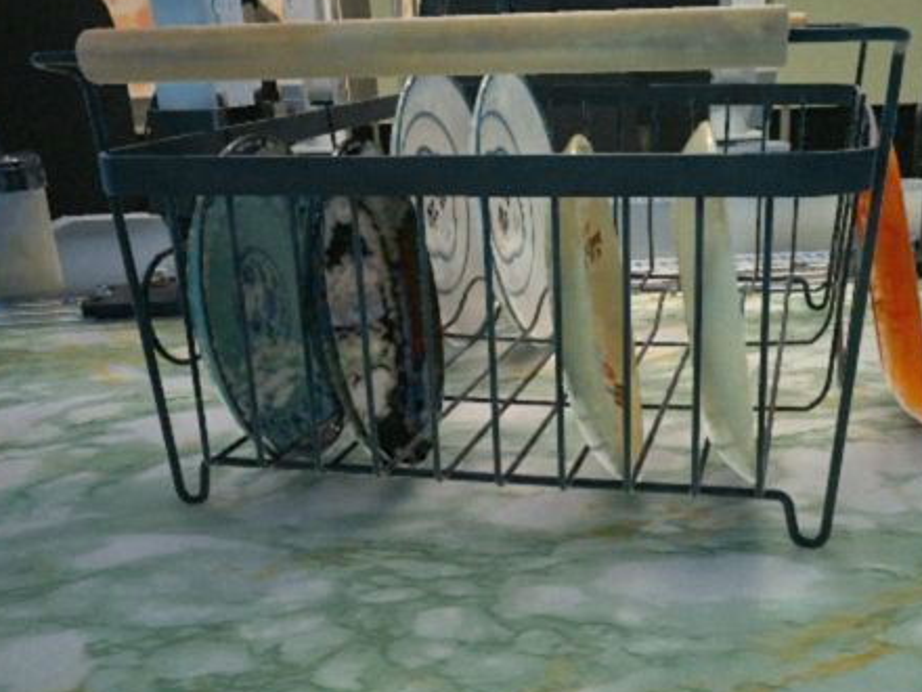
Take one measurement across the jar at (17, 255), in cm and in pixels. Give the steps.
Physical size ≈ 8.7 cm
Edge pixels: (4, 193), (27, 301)
Apparent size = √((27 − 4)² + (301 − 193)²) = 110 px
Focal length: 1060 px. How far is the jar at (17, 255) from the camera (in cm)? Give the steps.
Depth = focal length × physical size ÷ apparent size = 1060 × 8.7 ÷ 110 = 83.8 cm
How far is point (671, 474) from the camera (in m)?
0.50
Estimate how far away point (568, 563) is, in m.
0.42
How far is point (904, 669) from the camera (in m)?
0.34
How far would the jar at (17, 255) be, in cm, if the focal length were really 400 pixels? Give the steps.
Depth = focal length × physical size ÷ apparent size = 400 × 8.7 ÷ 110 = 31.6 cm
